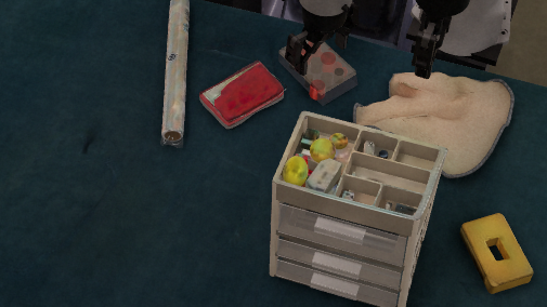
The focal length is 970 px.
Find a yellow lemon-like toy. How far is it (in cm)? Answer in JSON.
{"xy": [296, 176], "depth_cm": 127.9}
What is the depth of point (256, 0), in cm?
202.7
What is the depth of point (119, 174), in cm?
156.7
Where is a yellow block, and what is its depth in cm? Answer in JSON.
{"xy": [482, 258], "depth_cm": 147.0}
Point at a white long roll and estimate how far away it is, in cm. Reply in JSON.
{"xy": [182, 7], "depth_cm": 176.2}
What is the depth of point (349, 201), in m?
1.27
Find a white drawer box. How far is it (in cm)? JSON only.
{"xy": [314, 223], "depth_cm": 132.1}
